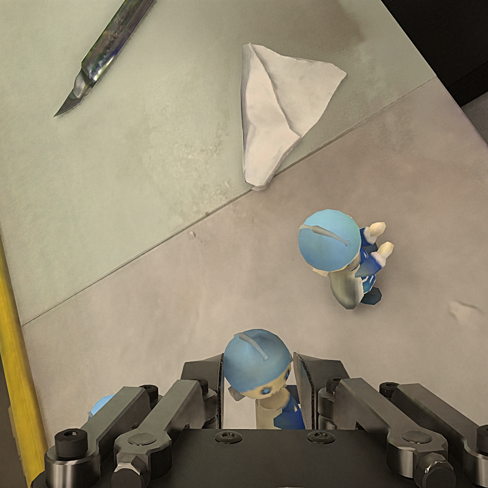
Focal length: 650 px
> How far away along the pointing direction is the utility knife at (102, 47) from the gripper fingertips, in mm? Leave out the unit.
181
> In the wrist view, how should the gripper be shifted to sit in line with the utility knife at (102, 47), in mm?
left by 91, up by 142
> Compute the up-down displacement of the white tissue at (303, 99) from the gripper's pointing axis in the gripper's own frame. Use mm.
up by 104
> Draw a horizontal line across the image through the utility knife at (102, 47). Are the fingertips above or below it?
below
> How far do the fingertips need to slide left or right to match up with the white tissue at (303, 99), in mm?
right by 26
